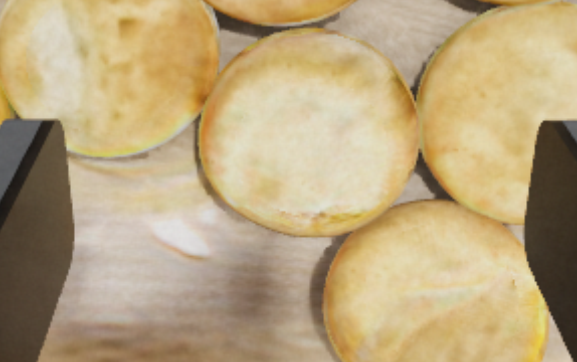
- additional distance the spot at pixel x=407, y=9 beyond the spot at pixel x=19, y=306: 0.293 meters.
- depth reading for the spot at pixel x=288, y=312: 0.438 meters.
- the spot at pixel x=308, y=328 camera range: 0.433 meters.
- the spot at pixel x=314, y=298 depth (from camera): 0.443 meters.
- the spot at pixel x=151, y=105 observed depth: 0.387 meters.
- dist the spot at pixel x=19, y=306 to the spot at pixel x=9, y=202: 0.012 meters.
